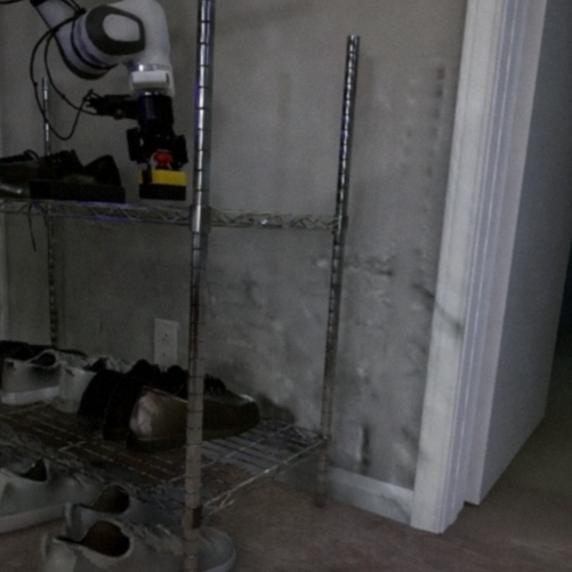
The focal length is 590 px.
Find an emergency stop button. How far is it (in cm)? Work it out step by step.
Location: (162, 175)
Edges: (162, 153), (162, 199)
Apparent size = 199 − 153 = 46 px
Actual size ≈ 9.6 cm
Distance from the camera = focal length × actual size ÷ apparent size = 590 × 9.6 ÷ 46 = 123.1 cm
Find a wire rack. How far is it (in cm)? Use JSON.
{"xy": [206, 3], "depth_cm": 72.5}
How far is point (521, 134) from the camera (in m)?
1.088
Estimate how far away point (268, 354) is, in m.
1.305
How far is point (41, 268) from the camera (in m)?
1.700
